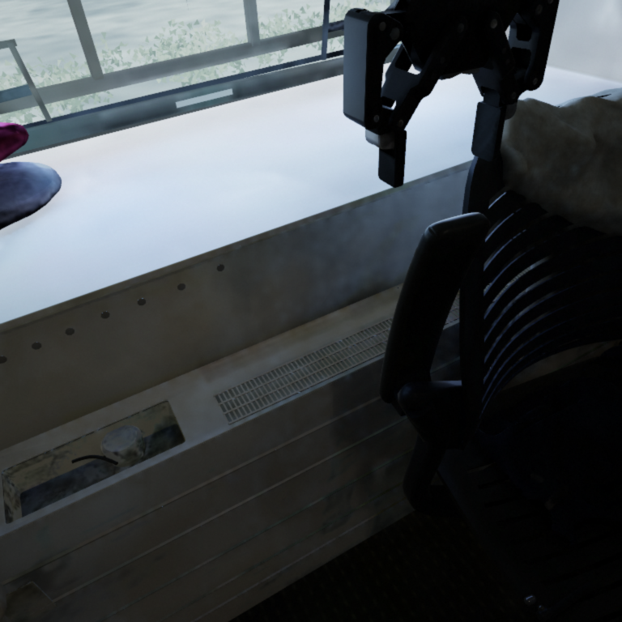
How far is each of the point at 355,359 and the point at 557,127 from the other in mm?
347

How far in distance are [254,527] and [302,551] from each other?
0.151 m

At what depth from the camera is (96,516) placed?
22.59 inches

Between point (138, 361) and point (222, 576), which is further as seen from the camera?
point (222, 576)

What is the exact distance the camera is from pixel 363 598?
968 millimetres

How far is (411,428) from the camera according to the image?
80.8 cm

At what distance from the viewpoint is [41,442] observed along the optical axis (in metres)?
0.612

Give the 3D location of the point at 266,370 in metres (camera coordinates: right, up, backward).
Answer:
(-0.058, -0.077, -0.674)

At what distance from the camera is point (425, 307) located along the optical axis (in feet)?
1.455

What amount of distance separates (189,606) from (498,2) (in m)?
0.826

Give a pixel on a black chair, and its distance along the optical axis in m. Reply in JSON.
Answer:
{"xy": [407, 357], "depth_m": 0.500}

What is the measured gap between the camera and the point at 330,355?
684 mm

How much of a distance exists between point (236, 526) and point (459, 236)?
20.90 inches

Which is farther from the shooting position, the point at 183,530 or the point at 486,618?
the point at 486,618

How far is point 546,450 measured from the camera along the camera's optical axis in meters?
0.645

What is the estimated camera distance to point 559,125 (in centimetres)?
51.2

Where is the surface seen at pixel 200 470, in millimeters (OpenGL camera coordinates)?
(-131, -189, -617)

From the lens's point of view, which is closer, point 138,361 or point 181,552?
point 138,361
